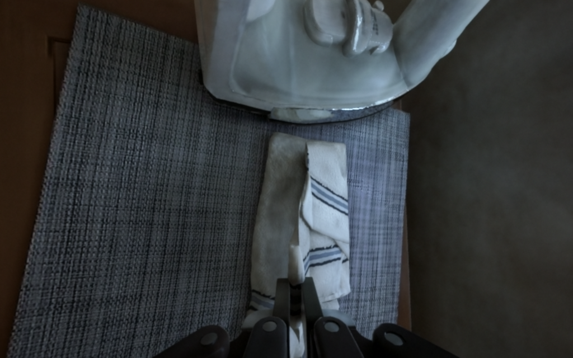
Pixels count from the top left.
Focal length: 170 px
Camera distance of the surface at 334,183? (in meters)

Depth: 0.174 meters.

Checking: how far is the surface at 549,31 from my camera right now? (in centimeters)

Looks like 16.7 centimeters.

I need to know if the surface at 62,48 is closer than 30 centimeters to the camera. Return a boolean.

True

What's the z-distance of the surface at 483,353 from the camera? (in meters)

Roughly 0.215 meters.

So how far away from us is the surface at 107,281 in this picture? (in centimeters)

Approximately 12.6 centimeters.

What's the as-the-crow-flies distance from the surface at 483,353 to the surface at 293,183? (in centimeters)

That's roughly 32.4 centimeters.

